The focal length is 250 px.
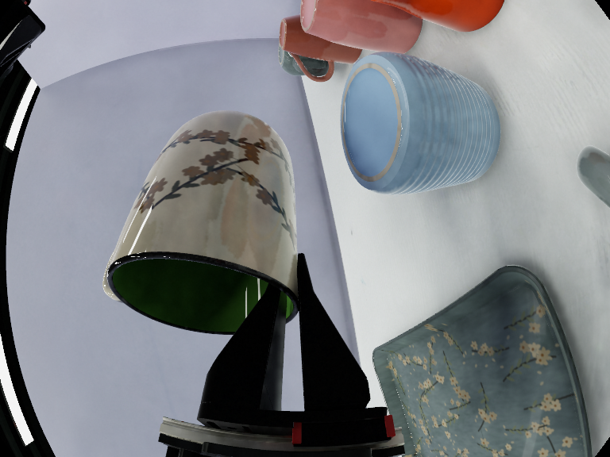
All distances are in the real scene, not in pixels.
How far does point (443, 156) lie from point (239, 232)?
0.115m

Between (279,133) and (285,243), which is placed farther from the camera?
(279,133)

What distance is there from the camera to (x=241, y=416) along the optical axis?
0.060 m

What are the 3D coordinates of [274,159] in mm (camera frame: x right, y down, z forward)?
(-17, -39, 140)

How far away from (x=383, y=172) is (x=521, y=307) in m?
0.141

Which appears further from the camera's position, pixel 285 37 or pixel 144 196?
pixel 285 37

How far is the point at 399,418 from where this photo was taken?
0.937ft

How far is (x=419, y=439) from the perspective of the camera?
0.244 meters

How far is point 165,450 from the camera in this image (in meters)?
0.347

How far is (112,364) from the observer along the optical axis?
37.0 centimetres

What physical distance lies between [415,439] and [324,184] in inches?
20.12

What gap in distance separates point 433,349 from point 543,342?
5.51 inches

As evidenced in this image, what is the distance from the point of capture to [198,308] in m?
0.159

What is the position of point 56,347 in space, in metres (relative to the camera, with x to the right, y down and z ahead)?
(-0.569, 0.272, 0.336)

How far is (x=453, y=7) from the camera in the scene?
10.1cm

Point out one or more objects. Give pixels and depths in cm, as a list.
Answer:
- cream mug [238,244]: 9.1 cm
- light blue mug [405,138]: 11.9 cm

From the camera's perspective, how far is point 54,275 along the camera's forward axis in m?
0.371

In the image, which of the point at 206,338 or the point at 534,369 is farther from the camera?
the point at 206,338
